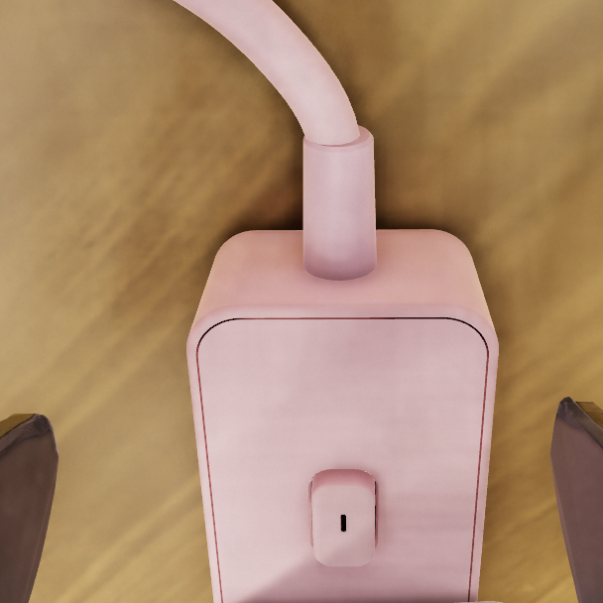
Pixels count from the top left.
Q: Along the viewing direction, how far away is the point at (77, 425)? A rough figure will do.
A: The point at (77, 425) sits about 18 cm away.
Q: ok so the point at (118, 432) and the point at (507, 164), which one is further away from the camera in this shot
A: The point at (118, 432) is deeper.
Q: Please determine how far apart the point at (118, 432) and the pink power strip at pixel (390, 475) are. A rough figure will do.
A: 6 cm or so.
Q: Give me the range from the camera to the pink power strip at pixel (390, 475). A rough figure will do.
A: The camera is 15 cm from the pink power strip at pixel (390, 475).
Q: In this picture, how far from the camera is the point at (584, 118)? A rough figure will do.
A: I'd estimate 15 cm.
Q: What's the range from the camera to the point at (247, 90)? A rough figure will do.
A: About 15 cm.
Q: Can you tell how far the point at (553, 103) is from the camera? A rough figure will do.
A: Maybe 15 cm.
